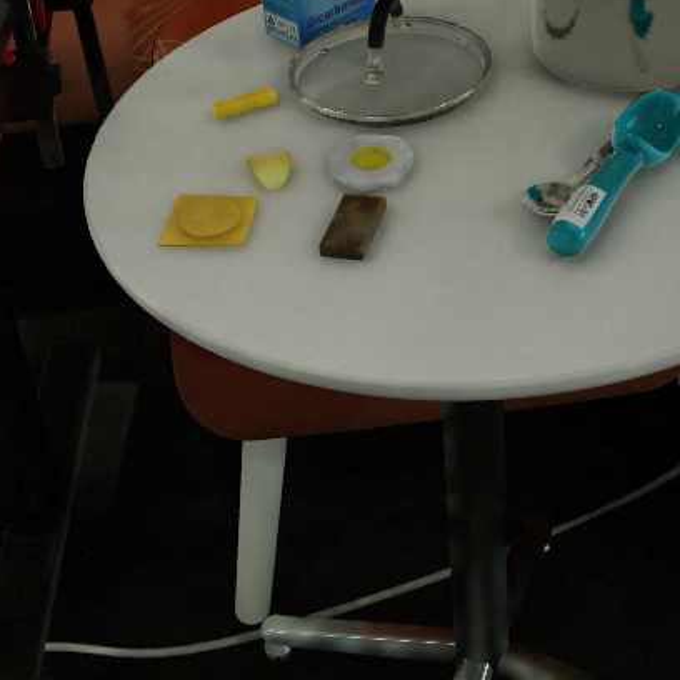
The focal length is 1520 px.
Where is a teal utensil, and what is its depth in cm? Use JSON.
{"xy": [574, 227], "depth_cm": 102.8}
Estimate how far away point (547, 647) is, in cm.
166.5
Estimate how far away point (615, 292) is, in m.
1.008
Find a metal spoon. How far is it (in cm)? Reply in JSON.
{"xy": [557, 192], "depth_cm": 110.0}
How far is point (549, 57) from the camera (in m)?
1.230
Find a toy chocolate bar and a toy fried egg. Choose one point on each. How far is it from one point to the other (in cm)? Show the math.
Toy chocolate bar: at (347, 224), depth ≈ 109.9 cm
Toy fried egg: at (350, 170), depth ≈ 115.8 cm
Difference across the image ≈ 4.4 cm
Depth difference = 115.8 - 109.9 = 5.9 cm
Total distance = √(difference across the image² + depth difference²) = √(4.4² + 5.9²) = 7.4 cm
